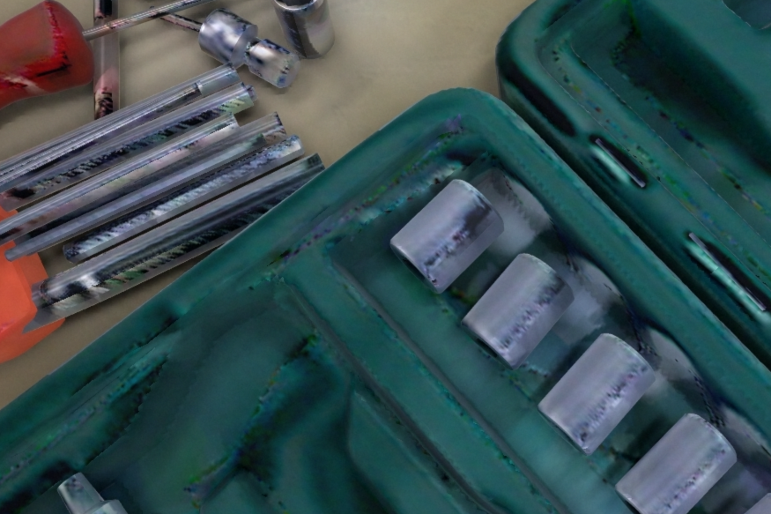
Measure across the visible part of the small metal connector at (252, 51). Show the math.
Physical size ≈ 2.5 cm
Opposite edges: (202, 23), (295, 75)
Size in the image = √((295 - 202)² + (75 - 23)²) = 107 px
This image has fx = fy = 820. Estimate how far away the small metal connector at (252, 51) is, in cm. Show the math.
Depth = focal length · physical size / size in the image = 820 · 2.5 / 107 = 19.2 cm
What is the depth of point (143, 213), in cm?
18.3
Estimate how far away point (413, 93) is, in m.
0.199
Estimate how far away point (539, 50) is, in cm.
17.5
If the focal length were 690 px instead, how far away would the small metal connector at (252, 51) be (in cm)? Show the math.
Depth = focal length · physical size / size in the image = 690 · 2.5 / 107 = 16.1 cm
